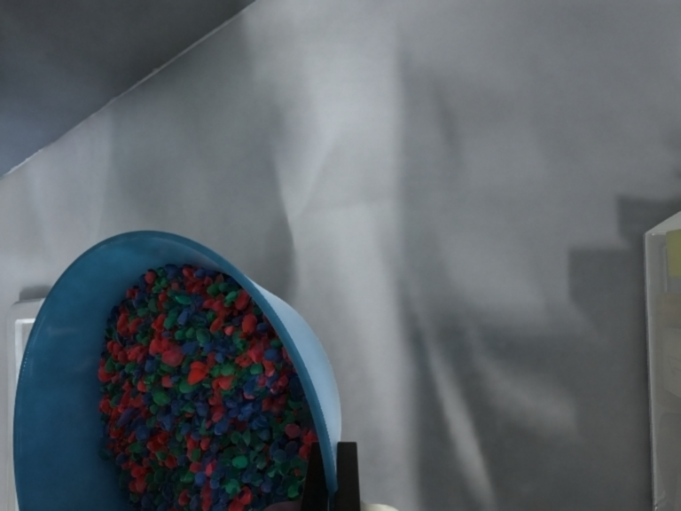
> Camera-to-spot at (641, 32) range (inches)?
6.8 in.
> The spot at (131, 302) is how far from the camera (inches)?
6.3 in.
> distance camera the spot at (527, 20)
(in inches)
7.7 in.
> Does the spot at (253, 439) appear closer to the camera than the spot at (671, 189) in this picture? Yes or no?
Yes.
